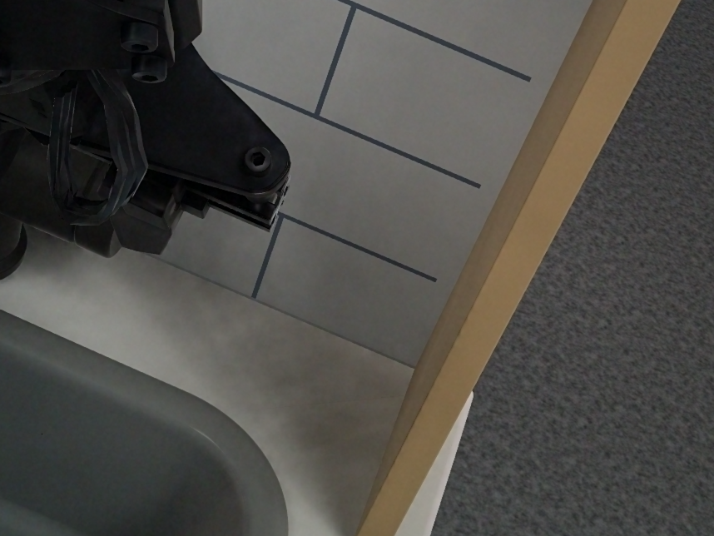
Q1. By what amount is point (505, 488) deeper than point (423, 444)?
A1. Approx. 36.9 inches

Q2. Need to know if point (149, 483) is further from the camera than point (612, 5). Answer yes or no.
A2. Yes

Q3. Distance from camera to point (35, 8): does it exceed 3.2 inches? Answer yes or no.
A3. Yes

